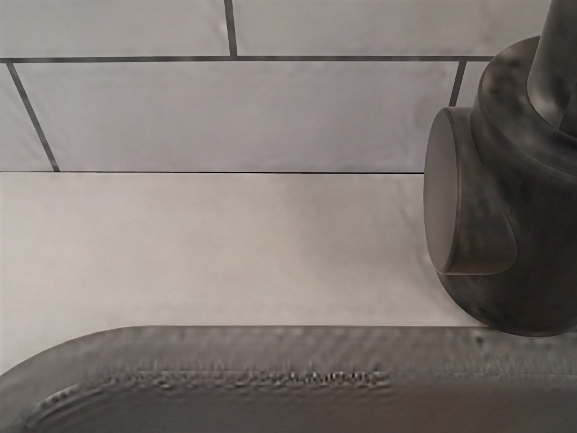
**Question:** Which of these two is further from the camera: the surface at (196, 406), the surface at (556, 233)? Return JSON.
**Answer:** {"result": "surface at (196, 406)"}

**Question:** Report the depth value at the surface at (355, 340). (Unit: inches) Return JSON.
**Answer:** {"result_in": 5.1}

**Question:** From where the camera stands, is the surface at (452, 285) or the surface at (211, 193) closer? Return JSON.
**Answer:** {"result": "surface at (452, 285)"}

